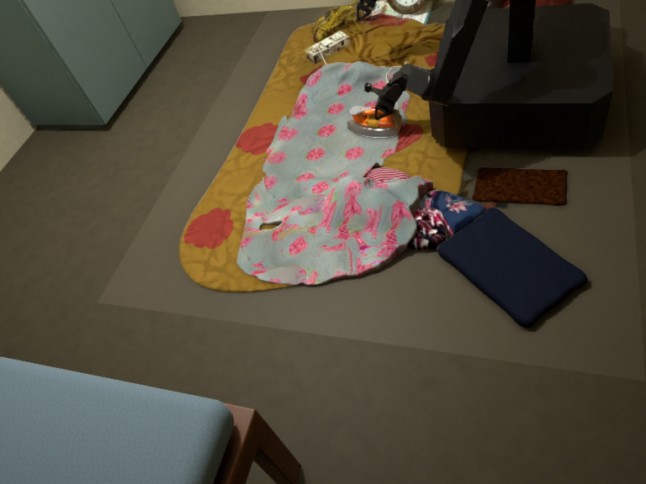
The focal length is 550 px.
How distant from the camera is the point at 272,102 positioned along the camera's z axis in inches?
101.63

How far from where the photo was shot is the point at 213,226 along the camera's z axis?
84.73 inches

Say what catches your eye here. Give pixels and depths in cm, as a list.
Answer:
- rust brown mat (499, 188): 194.6 cm
- blue flowered cloth (457, 209): 188.8 cm
- grey floral cloth (297, 197): 209.3 cm
- navy cloth (531, 280): 166.4 cm

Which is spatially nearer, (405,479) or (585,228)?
(405,479)

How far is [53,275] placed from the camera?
2.191 metres

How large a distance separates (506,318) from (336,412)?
576 mm

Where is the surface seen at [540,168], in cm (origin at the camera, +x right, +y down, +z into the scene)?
(78.2, -26.5, 197.5)

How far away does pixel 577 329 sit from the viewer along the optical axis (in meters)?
1.571

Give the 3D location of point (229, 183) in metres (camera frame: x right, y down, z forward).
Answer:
(-0.391, -0.244, 2.289)

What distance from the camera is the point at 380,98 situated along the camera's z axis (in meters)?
2.123

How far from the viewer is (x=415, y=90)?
6.044ft

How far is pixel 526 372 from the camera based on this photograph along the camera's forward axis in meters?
1.527

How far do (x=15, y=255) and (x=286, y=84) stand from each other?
1425mm

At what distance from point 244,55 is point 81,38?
2.624 feet

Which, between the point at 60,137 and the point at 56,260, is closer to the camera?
the point at 56,260

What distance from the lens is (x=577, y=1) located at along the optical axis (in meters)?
2.556

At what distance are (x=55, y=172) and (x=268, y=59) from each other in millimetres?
1193

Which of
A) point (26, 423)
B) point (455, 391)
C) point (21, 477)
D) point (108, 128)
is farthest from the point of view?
point (108, 128)
